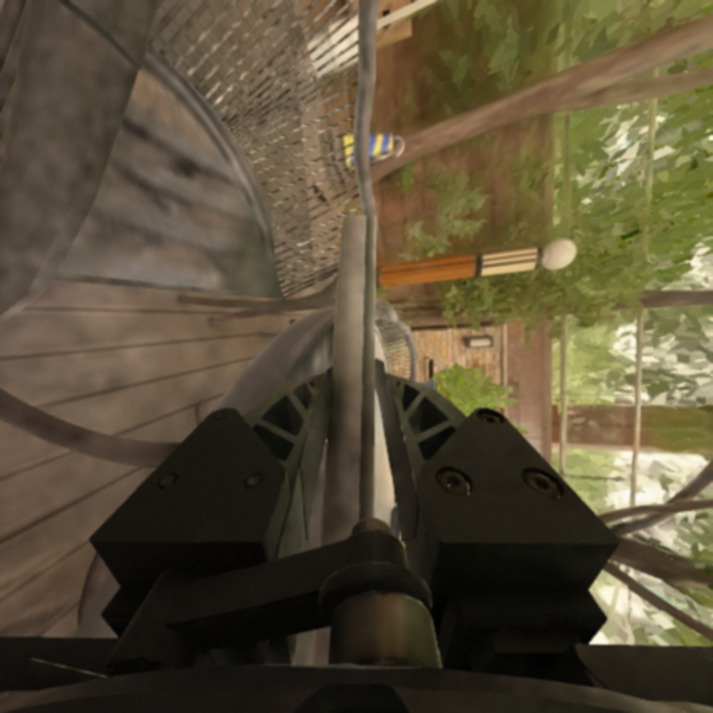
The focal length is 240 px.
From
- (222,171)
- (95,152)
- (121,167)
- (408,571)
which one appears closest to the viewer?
(408,571)

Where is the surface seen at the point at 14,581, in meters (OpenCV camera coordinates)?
(-0.689, 0.453, 0.479)

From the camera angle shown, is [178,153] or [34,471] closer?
[178,153]

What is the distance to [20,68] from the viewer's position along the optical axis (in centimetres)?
11.4

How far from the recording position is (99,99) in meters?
0.125

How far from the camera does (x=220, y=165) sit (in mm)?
495

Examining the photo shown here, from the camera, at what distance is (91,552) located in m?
0.588

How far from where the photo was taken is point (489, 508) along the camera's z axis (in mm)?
37

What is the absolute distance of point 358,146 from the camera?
548 millimetres

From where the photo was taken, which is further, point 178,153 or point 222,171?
point 222,171

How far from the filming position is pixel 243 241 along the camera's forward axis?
21.68 inches

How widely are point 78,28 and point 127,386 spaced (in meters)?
0.802

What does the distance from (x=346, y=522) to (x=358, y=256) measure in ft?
0.370

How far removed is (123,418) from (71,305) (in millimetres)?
310

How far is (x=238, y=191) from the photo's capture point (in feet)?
1.779

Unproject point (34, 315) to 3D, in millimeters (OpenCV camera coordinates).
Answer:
(-700, -89, 515)

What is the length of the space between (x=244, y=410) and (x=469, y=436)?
0.369ft
